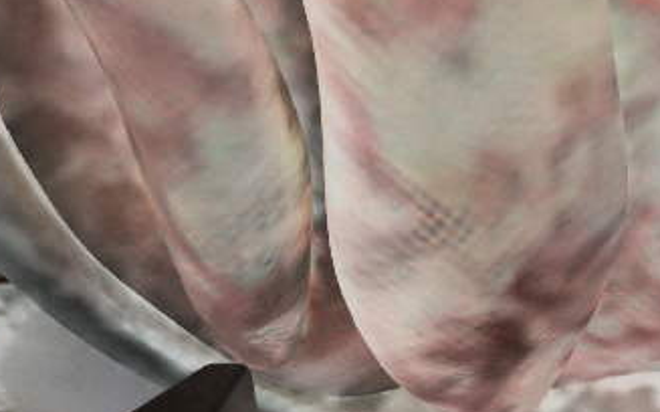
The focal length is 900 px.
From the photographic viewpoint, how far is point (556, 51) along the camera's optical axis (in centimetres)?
9.7

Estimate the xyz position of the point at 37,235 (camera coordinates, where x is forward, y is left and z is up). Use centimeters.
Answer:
(13.1, 4.0, -0.4)

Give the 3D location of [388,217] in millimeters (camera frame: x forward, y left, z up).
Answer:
(108, -7, -1)

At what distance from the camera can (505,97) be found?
9.9 centimetres

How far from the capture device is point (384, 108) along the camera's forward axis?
0.097 meters

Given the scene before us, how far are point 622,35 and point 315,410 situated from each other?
93 millimetres

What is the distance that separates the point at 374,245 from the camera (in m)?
0.113

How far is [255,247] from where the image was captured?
11.7cm

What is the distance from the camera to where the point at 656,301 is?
140 millimetres

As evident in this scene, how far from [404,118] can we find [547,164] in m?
0.020

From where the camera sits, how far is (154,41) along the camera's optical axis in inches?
3.78

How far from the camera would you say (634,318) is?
14.5cm

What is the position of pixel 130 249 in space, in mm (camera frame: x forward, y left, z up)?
(139, 29, -7)

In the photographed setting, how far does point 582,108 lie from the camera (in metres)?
0.103
